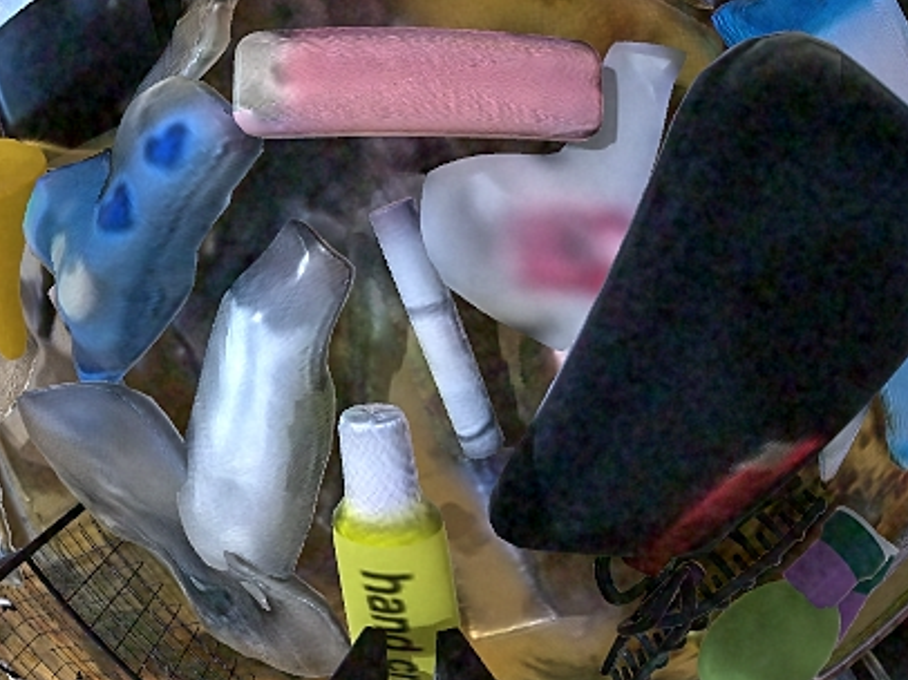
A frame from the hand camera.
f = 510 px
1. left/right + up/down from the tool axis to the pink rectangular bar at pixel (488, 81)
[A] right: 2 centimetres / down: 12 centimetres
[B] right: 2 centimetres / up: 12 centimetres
B
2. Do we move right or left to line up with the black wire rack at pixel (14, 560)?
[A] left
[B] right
A
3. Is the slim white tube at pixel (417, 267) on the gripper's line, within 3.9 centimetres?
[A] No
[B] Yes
A
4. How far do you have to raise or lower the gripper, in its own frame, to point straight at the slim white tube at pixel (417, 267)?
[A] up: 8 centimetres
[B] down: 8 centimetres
A
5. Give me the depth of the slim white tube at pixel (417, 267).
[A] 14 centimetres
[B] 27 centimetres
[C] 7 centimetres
A
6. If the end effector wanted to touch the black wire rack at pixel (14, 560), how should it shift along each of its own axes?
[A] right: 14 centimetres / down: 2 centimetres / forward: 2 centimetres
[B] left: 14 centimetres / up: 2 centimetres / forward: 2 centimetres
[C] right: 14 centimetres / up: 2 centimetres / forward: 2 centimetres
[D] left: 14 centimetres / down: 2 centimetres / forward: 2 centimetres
D
